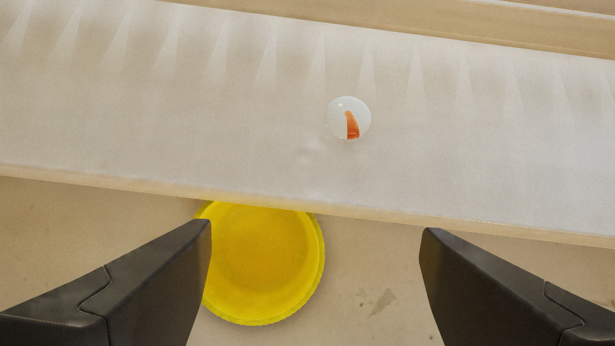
The camera is separated from the glass bead at (343,121) by 0.157m.
The camera is separated from the spot at (297,138) by 0.162m.
The camera is separated from the spot at (29,314) by 0.058m.
The camera is separated from the spot at (118,18) by 0.177m.
The camera is separated from the spot at (242,141) by 0.160m.
